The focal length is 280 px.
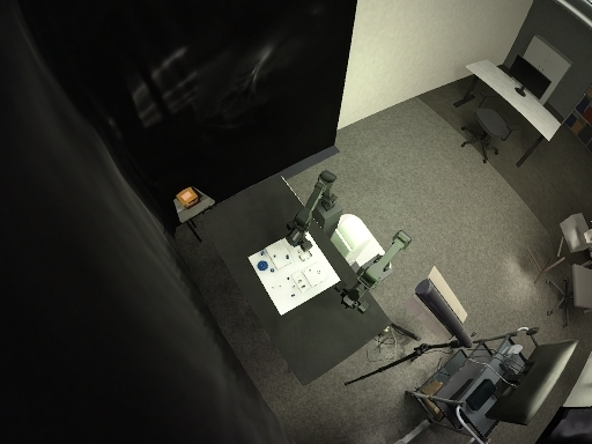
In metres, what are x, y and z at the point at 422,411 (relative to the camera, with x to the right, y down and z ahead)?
(1.084, 1.618, 1.891)

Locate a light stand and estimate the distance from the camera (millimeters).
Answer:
(452, 320), 772 millimeters

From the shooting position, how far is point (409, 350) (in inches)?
84.47

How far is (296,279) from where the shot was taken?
1551 mm

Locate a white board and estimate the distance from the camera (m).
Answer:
(303,265), 1.597 m

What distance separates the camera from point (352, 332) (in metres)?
1.431

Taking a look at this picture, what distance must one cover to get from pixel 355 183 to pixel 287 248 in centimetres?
153.7

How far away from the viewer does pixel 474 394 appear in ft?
4.047

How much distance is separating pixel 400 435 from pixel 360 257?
5.273 ft

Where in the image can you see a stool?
[205,200]

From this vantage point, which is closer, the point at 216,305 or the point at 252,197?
the point at 252,197

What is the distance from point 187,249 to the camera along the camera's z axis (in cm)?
255.5

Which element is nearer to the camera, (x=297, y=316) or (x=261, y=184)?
(x=297, y=316)

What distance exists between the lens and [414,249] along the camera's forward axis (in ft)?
8.456

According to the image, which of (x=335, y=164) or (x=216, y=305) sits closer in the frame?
(x=216, y=305)

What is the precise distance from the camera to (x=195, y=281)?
241.5 centimetres

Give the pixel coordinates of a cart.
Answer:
[465, 367]

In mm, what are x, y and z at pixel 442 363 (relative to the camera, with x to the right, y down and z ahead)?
(1298, 1257, 2076)

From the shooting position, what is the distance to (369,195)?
9.320 feet

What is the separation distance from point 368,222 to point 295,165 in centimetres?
96.8

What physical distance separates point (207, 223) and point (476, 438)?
209.5 centimetres
